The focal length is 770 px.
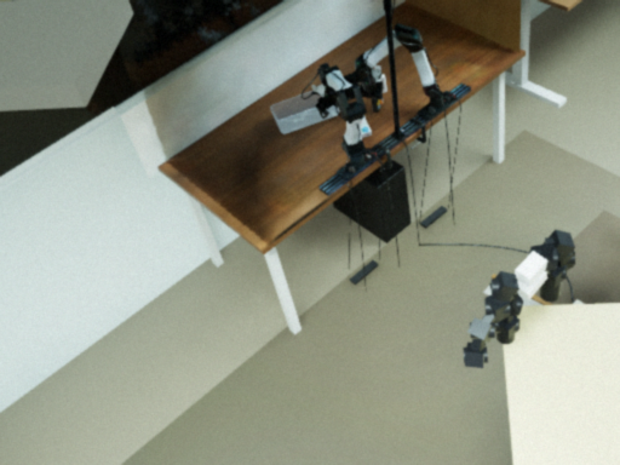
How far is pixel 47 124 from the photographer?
321.6 centimetres

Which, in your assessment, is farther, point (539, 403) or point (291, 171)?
point (291, 171)

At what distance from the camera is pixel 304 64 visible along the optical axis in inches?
156.24

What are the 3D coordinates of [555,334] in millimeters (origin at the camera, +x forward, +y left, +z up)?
(2697, -857, -358)

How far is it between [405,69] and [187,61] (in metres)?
1.077

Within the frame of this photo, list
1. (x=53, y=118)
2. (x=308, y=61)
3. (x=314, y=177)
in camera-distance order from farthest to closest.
(x=308, y=61)
(x=314, y=177)
(x=53, y=118)

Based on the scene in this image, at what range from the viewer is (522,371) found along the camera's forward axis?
262.6 centimetres

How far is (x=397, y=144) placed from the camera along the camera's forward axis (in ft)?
11.373

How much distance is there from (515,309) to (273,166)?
140.2 centimetres

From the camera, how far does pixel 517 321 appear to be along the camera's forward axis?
263.6 cm

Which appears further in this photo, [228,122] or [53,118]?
[228,122]

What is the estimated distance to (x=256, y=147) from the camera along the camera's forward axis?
143.05 inches

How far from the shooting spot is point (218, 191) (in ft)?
11.393

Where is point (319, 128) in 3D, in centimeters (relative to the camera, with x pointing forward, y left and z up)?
(364.1, -4.3, 48.8)

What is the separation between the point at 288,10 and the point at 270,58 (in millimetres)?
247

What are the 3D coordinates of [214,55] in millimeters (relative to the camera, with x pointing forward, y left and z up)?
(3566, 439, 820)

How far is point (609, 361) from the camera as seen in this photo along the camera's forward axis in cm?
259.3

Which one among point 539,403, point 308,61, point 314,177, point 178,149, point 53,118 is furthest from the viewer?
point 308,61

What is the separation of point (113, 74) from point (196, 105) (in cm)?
46.3

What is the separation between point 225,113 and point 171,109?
32.2 cm

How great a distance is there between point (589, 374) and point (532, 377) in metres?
0.184

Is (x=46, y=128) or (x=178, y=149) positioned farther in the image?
(x=178, y=149)

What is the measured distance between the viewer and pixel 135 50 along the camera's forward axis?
10.872ft
